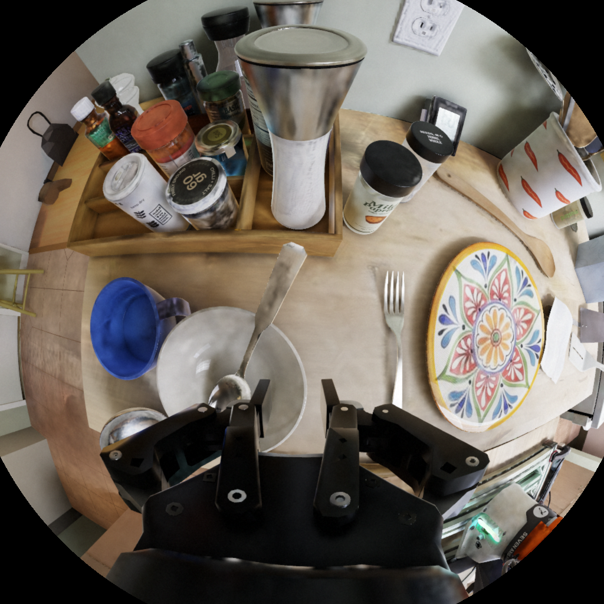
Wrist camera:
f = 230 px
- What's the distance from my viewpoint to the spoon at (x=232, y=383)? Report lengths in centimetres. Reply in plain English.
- In camera coordinates, the spoon at (x=232, y=383) has a depth of 20.7 centimeters.
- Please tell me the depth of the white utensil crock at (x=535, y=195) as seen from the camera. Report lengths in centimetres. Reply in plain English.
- Along the camera's viewing axis, the white utensil crock at (x=535, y=195) is 21.4 centimeters out.
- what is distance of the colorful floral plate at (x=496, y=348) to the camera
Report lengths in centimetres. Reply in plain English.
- Measured from the camera, the colorful floral plate at (x=496, y=348) is 24.4 centimeters away.
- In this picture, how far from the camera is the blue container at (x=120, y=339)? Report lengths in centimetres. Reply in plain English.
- Seen from the camera, the blue container at (x=120, y=339) lies at a depth of 23.0 centimeters.
